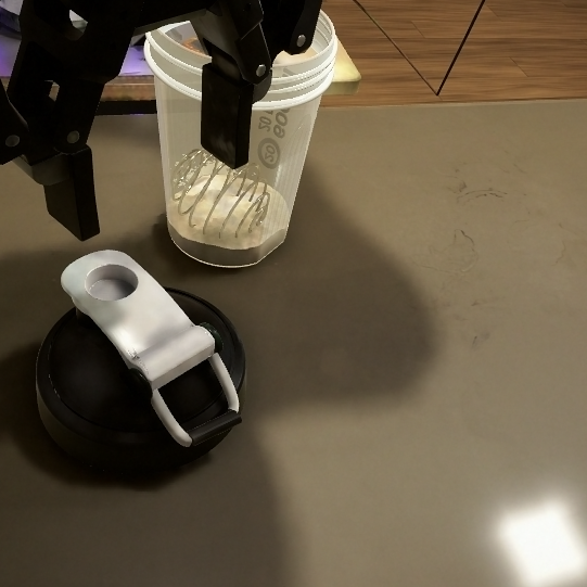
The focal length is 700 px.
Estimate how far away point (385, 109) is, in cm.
55.3
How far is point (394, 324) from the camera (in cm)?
39.0
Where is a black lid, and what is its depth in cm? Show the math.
Location: (174, 371)
Edge pixels: (43, 340), (245, 401)
Span in the image = √((245 − 43)² + (401 − 340)²) = 211 px
Actual span ≈ 9.5 cm
Distance from the camera = focal length × actual span ÷ span in the image = 700 × 9.5 ÷ 211 = 31.5 cm
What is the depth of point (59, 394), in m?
0.297
